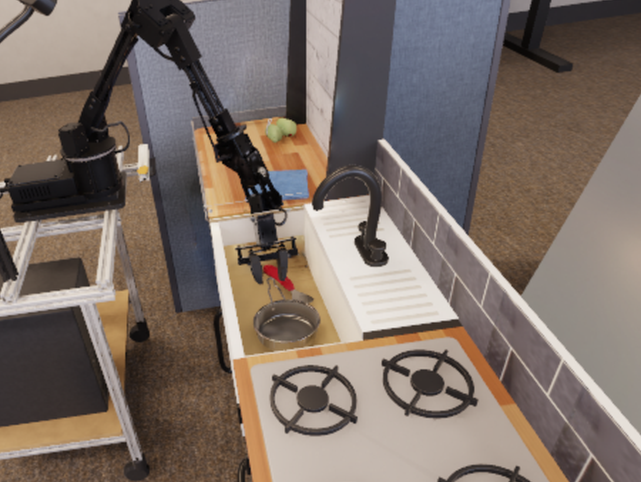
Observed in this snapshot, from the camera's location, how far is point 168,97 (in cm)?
118.9

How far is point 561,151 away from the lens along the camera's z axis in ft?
7.526

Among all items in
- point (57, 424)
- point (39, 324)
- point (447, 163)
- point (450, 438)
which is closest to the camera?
point (450, 438)

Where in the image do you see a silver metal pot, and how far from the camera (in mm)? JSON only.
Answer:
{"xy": [296, 325], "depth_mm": 818}

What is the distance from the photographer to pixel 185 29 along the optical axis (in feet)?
2.516

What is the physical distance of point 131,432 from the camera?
0.945 m

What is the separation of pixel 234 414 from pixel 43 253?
0.981m

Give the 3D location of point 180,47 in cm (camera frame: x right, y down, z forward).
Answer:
(-20.4, -27.1, 75.9)

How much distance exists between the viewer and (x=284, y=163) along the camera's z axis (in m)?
1.060

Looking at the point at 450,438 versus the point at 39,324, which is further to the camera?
the point at 39,324

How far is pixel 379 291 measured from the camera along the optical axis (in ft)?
2.435

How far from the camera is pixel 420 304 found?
0.723 m

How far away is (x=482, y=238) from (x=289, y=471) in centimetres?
140.8

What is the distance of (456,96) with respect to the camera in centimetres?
140.1

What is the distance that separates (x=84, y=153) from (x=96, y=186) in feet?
0.196

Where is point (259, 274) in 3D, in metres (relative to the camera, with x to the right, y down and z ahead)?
(-0.103, 0.055, 0.853)

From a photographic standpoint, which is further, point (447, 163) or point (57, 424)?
point (447, 163)

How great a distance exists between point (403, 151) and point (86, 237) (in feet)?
3.611
